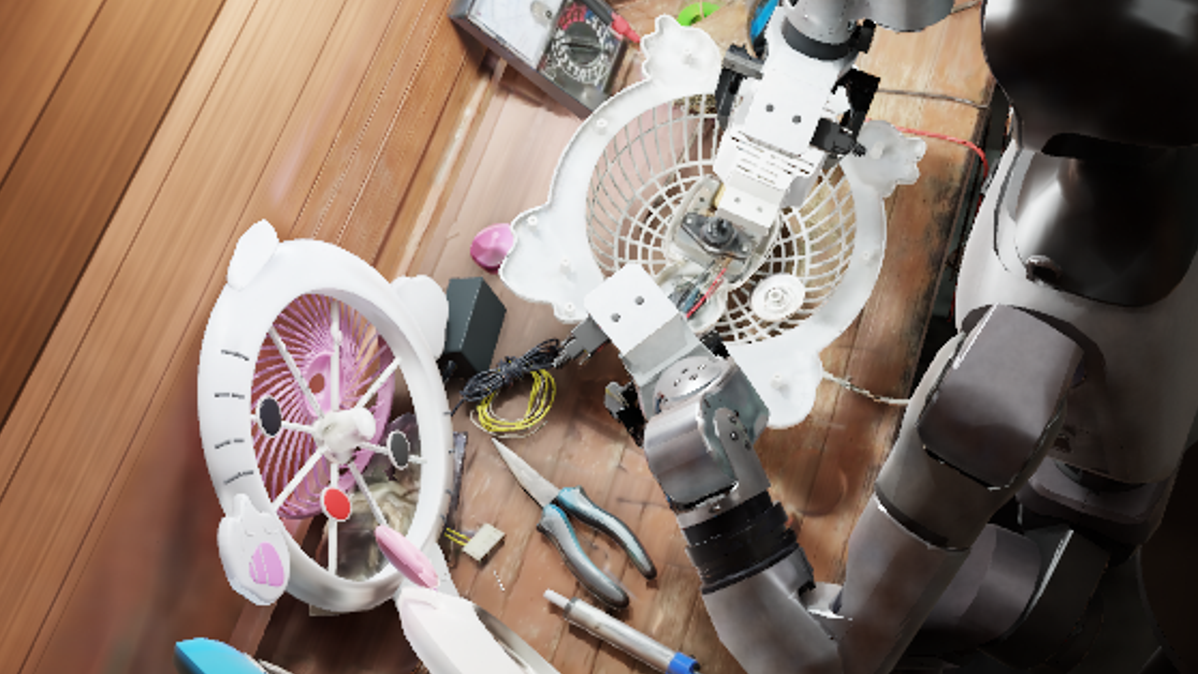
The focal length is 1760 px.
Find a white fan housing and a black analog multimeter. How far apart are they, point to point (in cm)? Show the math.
White fan housing: at (529, 269), depth: about 131.2 cm
Black analog multimeter: at (499, 9), depth: about 142.6 cm
Offset across the image: about 21.7 cm
Depth offset = 142.6 - 131.2 = 11.4 cm
Straight-line distance = sqrt(offset across the image^2 + depth offset^2) = sqrt(21.7^2 + 11.4^2) = 24.5 cm
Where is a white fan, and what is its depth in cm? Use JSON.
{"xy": [458, 651], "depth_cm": 104.2}
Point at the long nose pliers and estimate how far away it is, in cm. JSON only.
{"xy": [552, 529], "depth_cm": 132.9}
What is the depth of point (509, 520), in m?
1.349
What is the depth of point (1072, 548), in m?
1.312
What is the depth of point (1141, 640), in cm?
199.7
